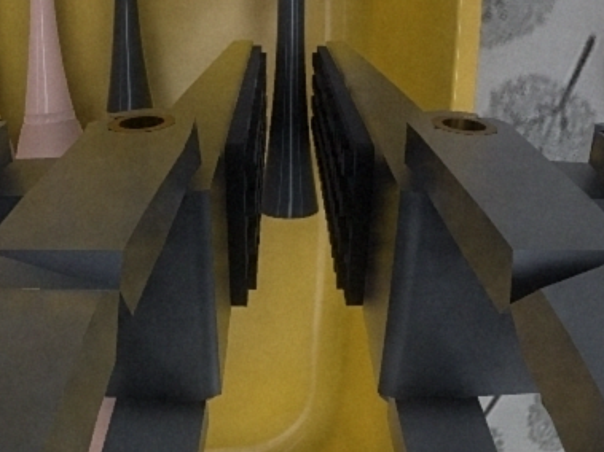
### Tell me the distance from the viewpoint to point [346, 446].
8.0 in

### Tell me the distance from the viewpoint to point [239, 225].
2.6 in

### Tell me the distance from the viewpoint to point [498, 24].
7.3 in

